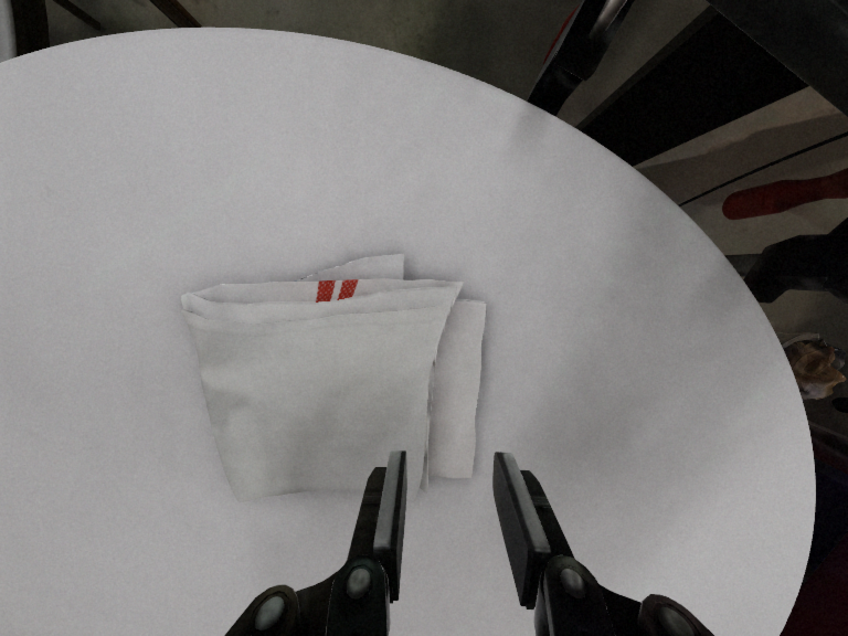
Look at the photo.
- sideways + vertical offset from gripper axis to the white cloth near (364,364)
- Jog 4.7 centimetres left and 2.1 centimetres up.
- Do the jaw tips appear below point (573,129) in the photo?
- Yes.
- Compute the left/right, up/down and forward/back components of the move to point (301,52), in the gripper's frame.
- Move 7.6 centimetres left, 19.3 centimetres up and 8.3 centimetres forward.
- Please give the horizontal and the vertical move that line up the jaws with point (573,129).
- Adjust 7.6 centimetres right and 15.6 centimetres up.
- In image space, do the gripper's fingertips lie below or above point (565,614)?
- In the camera image, the gripper's fingertips are above point (565,614).
